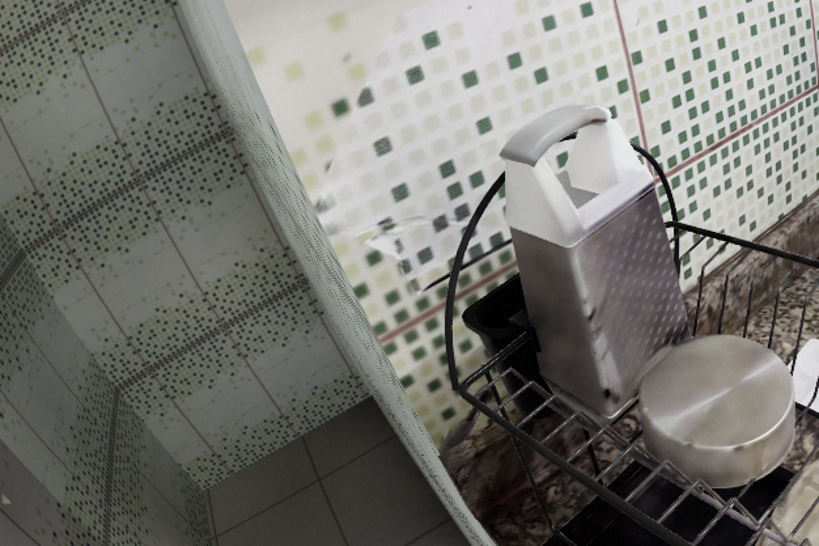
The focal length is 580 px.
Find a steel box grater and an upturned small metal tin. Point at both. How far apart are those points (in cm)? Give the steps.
Steel box grater: at (571, 271), depth ≈ 28.6 cm
Upturned small metal tin: at (690, 423), depth ≈ 29.0 cm
Offset in the image plane ≈ 10.7 cm
Depth offset = 29.0 − 28.6 = 0.4 cm
Total distance = √(offset in the image plane² + depth offset²) = √(10.7² + 0.4²) = 10.7 cm
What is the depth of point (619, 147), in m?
0.294
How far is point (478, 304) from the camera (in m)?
0.398
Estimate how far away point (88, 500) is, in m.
1.113
